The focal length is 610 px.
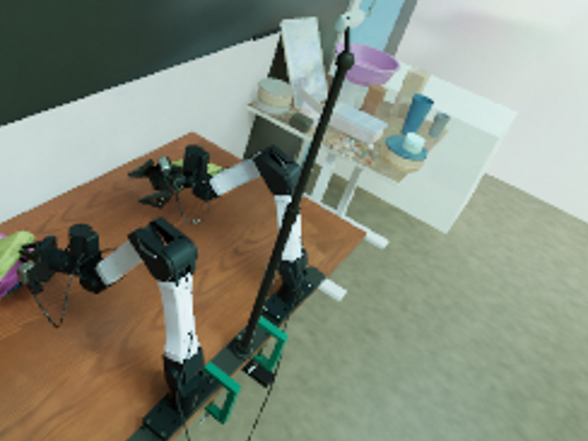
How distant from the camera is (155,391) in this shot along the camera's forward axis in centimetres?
146.4

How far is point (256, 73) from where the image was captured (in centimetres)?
270.3

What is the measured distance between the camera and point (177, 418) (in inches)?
54.55

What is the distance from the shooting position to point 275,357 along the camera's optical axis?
1.727 metres

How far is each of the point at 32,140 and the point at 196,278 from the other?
24.45 inches

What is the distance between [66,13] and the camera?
4.883ft

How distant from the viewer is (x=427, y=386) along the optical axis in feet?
9.358

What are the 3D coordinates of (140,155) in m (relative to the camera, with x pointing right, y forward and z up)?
(-0.591, 2.203, 0.248)

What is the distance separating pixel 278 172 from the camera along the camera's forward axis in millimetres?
1590

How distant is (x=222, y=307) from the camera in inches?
68.88

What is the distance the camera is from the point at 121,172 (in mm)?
2084

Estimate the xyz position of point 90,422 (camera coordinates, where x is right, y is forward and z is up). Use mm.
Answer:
(-463, 1343, -438)

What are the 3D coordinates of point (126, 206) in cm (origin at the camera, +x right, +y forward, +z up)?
(-56.9, 195.0, 5.3)
